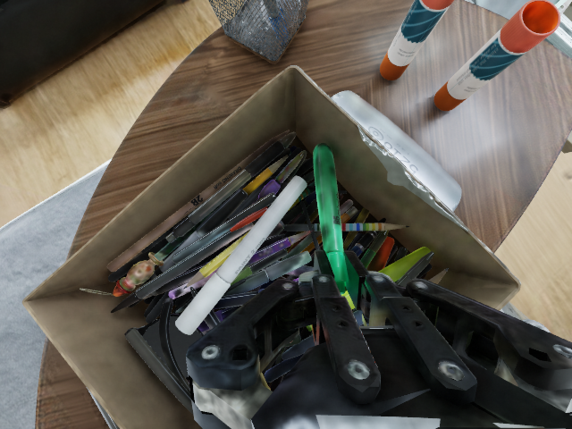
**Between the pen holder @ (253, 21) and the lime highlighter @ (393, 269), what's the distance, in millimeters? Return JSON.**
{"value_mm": 305}

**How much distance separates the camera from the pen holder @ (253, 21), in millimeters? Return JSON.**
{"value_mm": 279}

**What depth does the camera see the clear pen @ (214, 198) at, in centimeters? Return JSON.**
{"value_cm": 20.2}

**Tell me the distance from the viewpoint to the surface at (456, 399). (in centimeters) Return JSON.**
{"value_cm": 6.3}

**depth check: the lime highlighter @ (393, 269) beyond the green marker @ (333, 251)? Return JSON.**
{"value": true}

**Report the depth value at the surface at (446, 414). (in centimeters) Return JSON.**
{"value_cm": 6.2}

